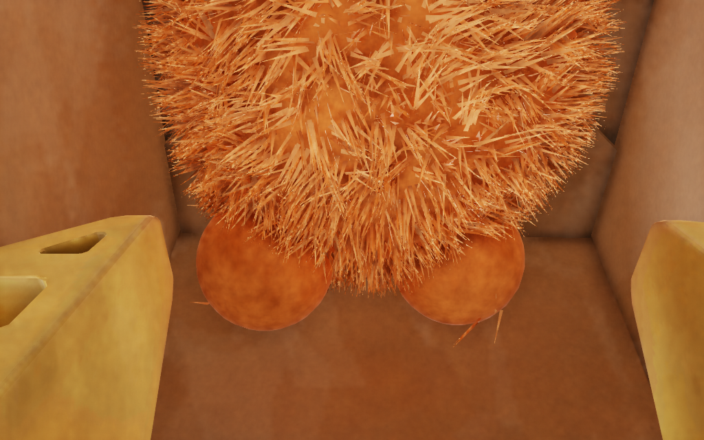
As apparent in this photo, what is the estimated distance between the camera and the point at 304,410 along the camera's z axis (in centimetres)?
16.6

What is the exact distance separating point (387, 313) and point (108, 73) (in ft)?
0.304

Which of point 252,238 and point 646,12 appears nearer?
point 252,238

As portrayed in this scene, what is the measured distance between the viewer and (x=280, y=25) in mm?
113

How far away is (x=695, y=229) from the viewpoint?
0.086 metres

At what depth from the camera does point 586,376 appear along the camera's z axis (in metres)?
0.173

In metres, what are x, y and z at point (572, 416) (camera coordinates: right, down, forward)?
(0.051, 0.045, 0.164)

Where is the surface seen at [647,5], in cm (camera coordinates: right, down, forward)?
(7.4, -5.4, 17.7)

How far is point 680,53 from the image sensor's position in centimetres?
16.0

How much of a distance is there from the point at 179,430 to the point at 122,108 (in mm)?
76

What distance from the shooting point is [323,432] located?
160 mm

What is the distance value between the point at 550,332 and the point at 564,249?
3.7 centimetres

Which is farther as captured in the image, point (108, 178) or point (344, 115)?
point (108, 178)

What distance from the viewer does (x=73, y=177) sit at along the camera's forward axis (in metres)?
0.142

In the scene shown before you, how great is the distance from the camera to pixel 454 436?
6.27 inches

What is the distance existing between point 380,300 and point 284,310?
5.6cm

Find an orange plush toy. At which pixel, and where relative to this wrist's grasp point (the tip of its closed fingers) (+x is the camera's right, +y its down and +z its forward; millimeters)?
(422,137), offset (5, -17, 24)

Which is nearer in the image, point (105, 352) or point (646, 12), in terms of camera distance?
point (105, 352)
